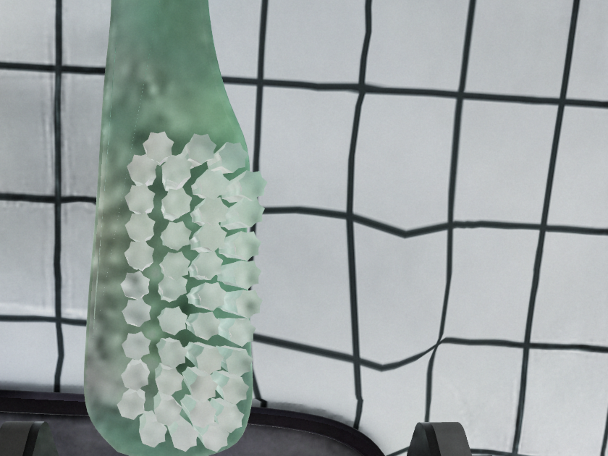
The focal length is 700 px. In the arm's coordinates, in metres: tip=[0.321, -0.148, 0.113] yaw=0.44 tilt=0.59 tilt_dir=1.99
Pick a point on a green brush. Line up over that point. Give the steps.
Green brush: at (161, 40)
Where the gripper would land: (231, 415)
Gap right in the image ~ -0.013 m
Gap up in the image ~ 0.074 m
Image right, in the arm's axes = (cos(yaw), sin(yaw)) = (cos(0.44), sin(0.44)) = (0.905, 0.426)
Image up, in the arm's axes = (-sin(yaw), cos(yaw)) = (-0.426, 0.905)
Move = gap right * image right + gap up * image up = -0.013 * (0.905, 0.426) + 0.074 * (-0.426, 0.905) = (-0.043, 0.061) m
Target = tip + move = (0.321, -0.148) + (-0.043, 0.061) = (0.278, -0.087) m
Distance to move = sqrt((-0.043)**2 + 0.061**2) = 0.075 m
Already lined up (within 0.02 m)? 0.075 >= 0.02, so no
